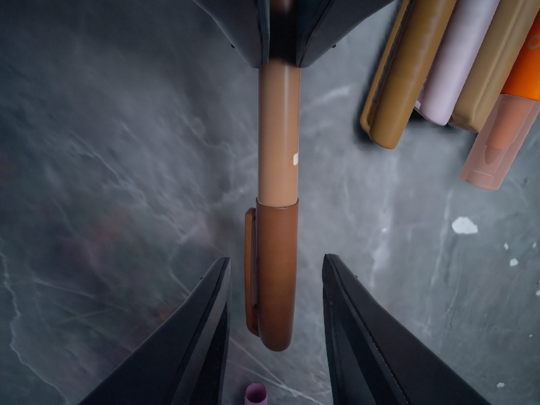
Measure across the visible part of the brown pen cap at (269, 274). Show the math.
Physical size ~ 1.7 cm
Edges: (244, 274), (296, 275)
Size in the image = sqrt((296 - 244)**2 + (275 - 274)**2) = 52 px
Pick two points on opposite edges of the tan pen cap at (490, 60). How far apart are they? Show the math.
Physical size ~ 1.4 cm
Edges: (476, 54), (511, 70)
Size in the image = sqrt((511 - 476)**2 + (70 - 54)**2) = 38 px
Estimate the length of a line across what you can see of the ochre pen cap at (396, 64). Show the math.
Physical size ~ 1.8 cm
Edges: (380, 58), (426, 76)
Size in the image = sqrt((426 - 380)**2 + (76 - 58)**2) = 49 px
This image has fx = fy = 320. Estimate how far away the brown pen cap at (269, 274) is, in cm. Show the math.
Distance = focal length * physical size / size in the image = 320 * 1.7 / 52 = 10.5 cm
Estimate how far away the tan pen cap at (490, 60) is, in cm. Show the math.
Distance = focal length * physical size / size in the image = 320 * 1.4 / 38 = 11.8 cm
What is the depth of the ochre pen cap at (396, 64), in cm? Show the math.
Distance = focal length * physical size / size in the image = 320 * 1.8 / 49 = 11.8 cm
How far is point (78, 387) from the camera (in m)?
0.191
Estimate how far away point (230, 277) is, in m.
0.123
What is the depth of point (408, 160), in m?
0.140
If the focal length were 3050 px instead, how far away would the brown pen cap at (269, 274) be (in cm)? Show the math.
Distance = focal length * physical size / size in the image = 3050 * 1.7 / 52 = 99.7 cm
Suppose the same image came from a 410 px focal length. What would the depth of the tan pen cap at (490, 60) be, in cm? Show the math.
Distance = focal length * physical size / size in the image = 410 * 1.4 / 38 = 15.1 cm
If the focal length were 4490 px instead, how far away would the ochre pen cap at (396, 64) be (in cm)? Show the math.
Distance = focal length * physical size / size in the image = 4490 * 1.8 / 49 = 164.9 cm
